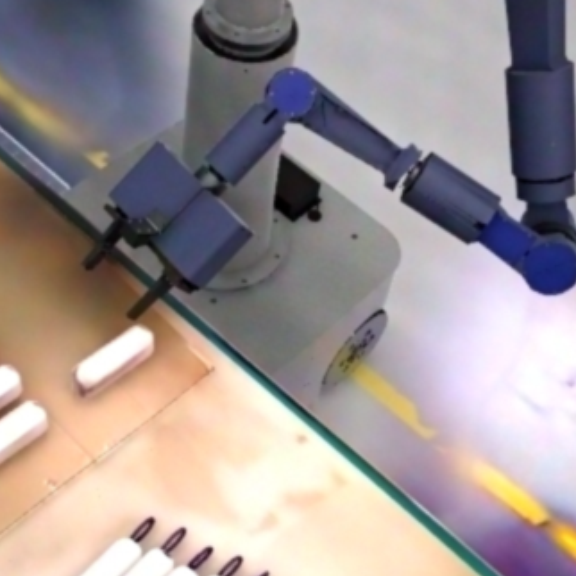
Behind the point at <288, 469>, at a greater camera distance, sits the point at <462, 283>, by 126 centimetres.
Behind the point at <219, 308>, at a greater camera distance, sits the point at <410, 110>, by 84 centimetres.
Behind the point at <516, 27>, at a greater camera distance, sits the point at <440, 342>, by 117 centimetres.
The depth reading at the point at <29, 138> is 259 centimetres.
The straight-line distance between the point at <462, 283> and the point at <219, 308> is 73 centimetres.
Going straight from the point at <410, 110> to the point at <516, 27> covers 161 centimetres.
